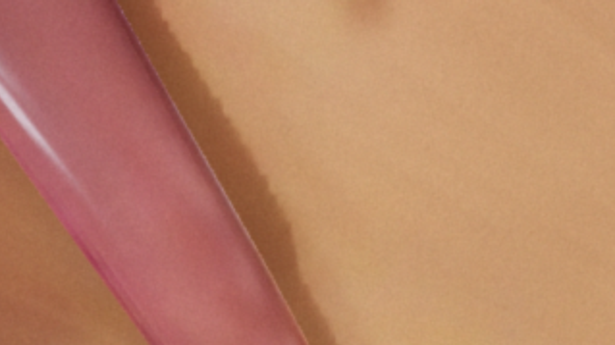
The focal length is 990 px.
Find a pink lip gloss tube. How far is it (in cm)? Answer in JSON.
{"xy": [43, 97], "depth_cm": 12.6}
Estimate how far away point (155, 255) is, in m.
0.131
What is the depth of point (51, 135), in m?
0.127
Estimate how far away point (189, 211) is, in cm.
13.2
